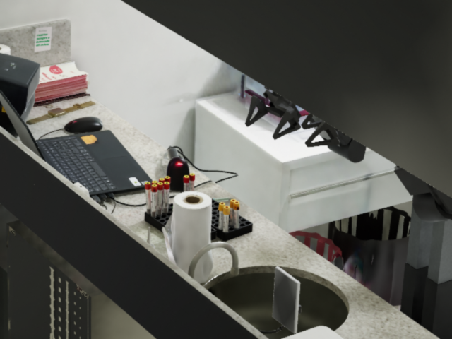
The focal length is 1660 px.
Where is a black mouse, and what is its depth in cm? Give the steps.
Pixel: (87, 122)
Opposite edges: (64, 126), (102, 123)
Apparent size = sqrt((102 - 64)^2 + (126 - 123)^2) = 38 px
Actual size ≈ 10.7 cm
Depth = focal length * actual size / apparent size = 1660 * 10.7 / 38 = 467.4 cm
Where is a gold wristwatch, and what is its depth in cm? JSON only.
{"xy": [56, 113], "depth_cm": 475.9}
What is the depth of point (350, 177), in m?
5.078
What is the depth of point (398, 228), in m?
5.640
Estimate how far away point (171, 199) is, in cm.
433.1
